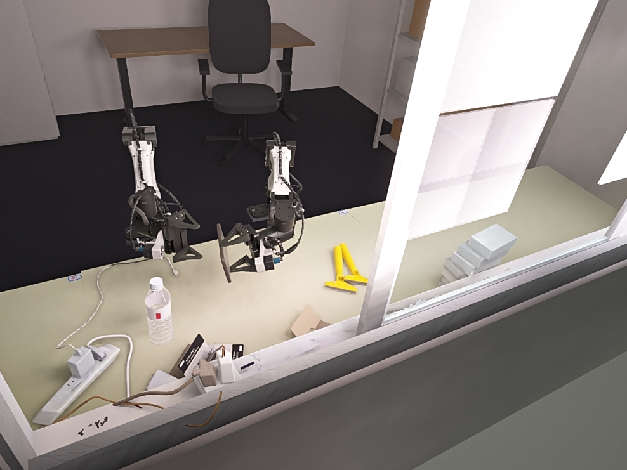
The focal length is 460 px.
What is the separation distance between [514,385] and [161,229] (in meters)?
1.456

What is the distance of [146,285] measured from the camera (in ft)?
4.772

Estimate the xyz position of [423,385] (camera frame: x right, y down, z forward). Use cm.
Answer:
(32.3, 44.2, 134.3)

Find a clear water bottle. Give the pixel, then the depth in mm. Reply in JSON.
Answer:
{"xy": [157, 316], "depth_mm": 1197}

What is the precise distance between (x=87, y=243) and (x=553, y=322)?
2433 mm

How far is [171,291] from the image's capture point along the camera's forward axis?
4.739 ft

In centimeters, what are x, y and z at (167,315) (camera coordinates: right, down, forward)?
(-39.0, 21.5, 121.6)

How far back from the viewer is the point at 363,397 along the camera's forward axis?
1193mm

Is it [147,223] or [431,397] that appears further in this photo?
[431,397]

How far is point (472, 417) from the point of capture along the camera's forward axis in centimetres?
177.7

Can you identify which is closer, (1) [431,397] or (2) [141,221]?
(2) [141,221]

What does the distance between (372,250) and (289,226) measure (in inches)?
22.40

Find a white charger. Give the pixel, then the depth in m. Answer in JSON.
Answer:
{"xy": [79, 369], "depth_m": 1.127}

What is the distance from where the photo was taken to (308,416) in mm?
1107

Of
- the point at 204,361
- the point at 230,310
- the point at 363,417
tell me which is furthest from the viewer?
the point at 230,310

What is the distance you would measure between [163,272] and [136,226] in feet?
0.883

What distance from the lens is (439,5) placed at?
666mm

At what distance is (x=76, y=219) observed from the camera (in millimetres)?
2851

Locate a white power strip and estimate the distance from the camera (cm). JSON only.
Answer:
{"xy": [66, 398], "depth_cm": 110.0}

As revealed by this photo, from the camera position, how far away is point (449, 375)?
55.03 inches
